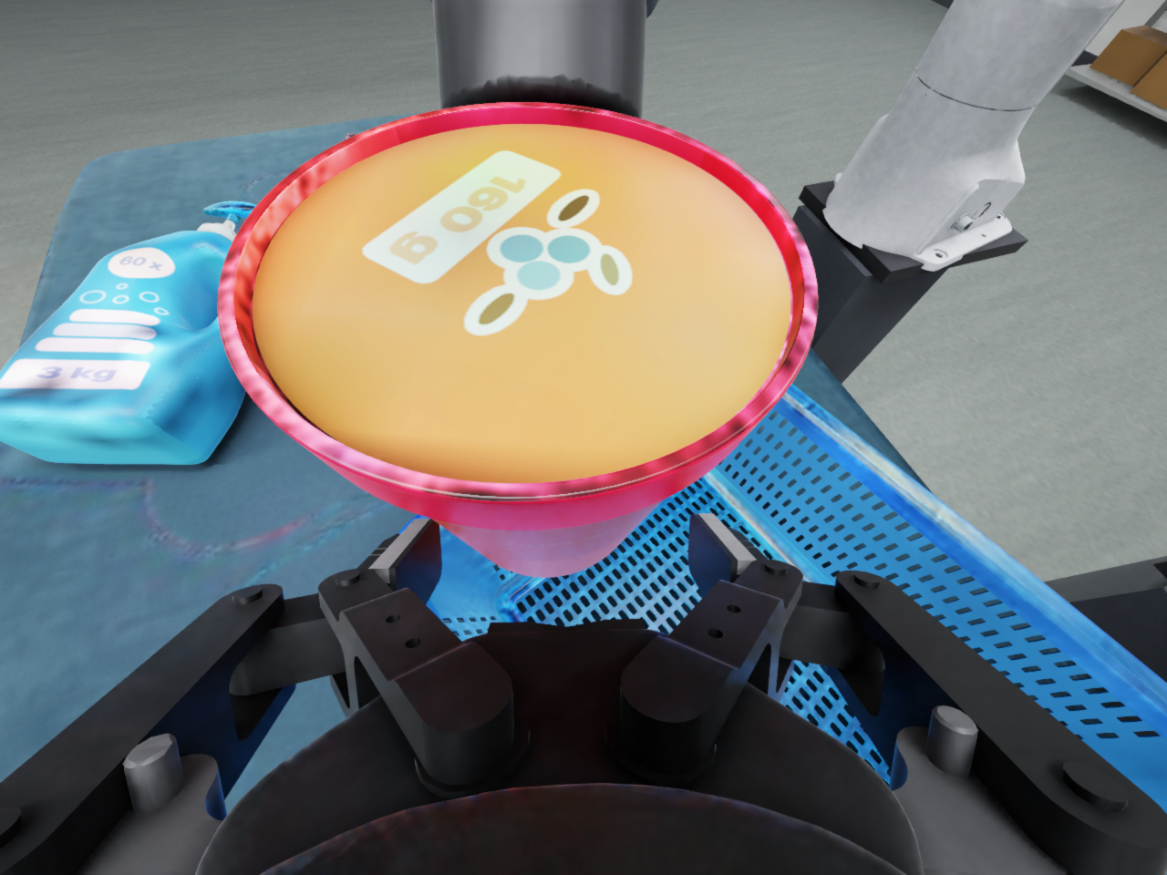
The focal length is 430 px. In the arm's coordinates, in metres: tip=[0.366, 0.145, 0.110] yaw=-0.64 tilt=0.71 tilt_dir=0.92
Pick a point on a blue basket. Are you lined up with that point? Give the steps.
Blue basket: pixel (1114, 667)
Spot straight below the gripper: (566, 556)
Offset right in the picture ≈ 0.255 m
Offset up in the picture ≈ -0.048 m
Picture right, in the arm's axes = (cos(yaw), sin(yaw)) = (cos(-0.64), sin(-0.64)) = (0.802, -0.597)
Picture up, in the arm's axes = (-sin(yaw), cos(yaw)) = (0.597, 0.802)
Move = offset right × picture right + offset up × picture up = 0.255 × (0.802, -0.597) + (-0.048) × (0.597, 0.802) = (0.176, -0.191) m
Target = tip + move = (0.366, 0.145) + (0.176, -0.191) = (0.542, -0.046) m
Distance to move = √(0.176² + (-0.191)²) = 0.260 m
Lined up (within 0.02 m)? 0.260 ≥ 0.02, so no
